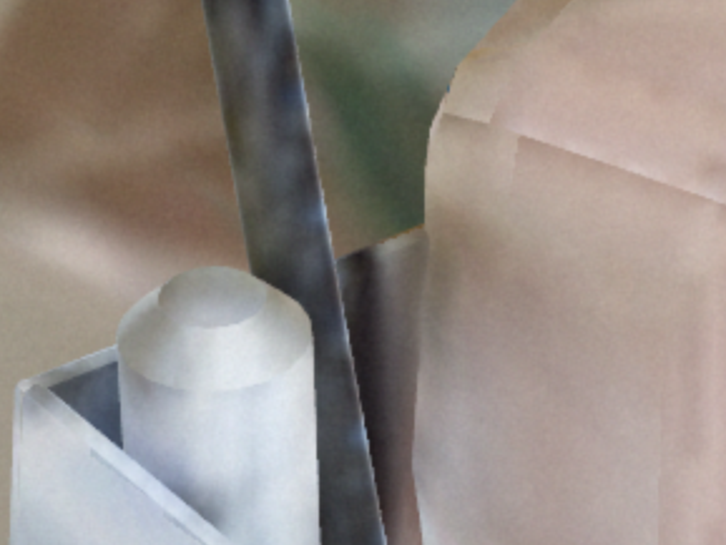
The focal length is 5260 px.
Q: Give the depth of the point at x=486, y=141 relative to the camera. (in cm) Answer in JSON.
A: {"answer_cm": 45.9}
Q: Estimate depth: the point at x=433, y=463. (in cm) Answer in JSON.
A: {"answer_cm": 47.6}
Q: The point at x=385, y=259 is how far from the camera? (in cm) Answer in JSON.
A: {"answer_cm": 46.6}
Q: Distance between the point at x=167, y=521 and the point at x=440, y=415 please
(in cm) Answer in JSON.
A: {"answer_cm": 4.6}
Q: Tell me how far into the scene the point at x=31, y=488 sits, measured from the camera. (in cm) Answer in JSON.
A: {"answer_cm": 44.9}
Q: What's the 3D distance the point at x=433, y=463 to the point at x=385, y=259? (in cm) Answer in JSON.
A: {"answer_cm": 2.2}
Q: Could you estimate how far the point at x=440, y=415 is from the camera? (in cm) Answer in JSON.
A: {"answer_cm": 47.4}
